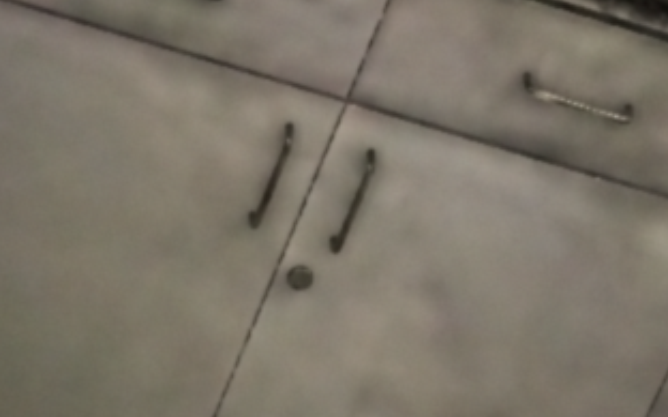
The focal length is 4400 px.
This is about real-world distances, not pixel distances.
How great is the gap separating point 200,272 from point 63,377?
0.18 meters

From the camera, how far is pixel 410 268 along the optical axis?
416.8 cm

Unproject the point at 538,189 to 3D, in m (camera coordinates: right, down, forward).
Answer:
(0.192, -0.018, 4.126)

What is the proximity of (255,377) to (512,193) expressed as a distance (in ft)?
1.04

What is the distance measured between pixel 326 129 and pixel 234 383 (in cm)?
29.7

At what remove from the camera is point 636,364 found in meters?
4.23

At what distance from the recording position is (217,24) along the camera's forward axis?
402.6cm

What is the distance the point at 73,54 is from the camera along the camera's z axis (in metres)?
4.03

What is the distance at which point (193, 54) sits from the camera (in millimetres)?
4045

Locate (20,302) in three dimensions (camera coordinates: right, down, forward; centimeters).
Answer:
(-29.8, 8.9, 417.5)

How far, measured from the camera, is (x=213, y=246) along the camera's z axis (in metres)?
4.15

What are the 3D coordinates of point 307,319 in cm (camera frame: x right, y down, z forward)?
(-2.6, 10.6, 419.5)

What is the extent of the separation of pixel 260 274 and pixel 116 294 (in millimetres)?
138

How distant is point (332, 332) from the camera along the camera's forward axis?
13.793 feet

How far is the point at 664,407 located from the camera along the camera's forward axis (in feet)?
13.99

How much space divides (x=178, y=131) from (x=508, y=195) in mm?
317

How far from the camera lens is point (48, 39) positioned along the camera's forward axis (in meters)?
4.03

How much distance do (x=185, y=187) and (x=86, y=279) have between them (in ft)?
0.45
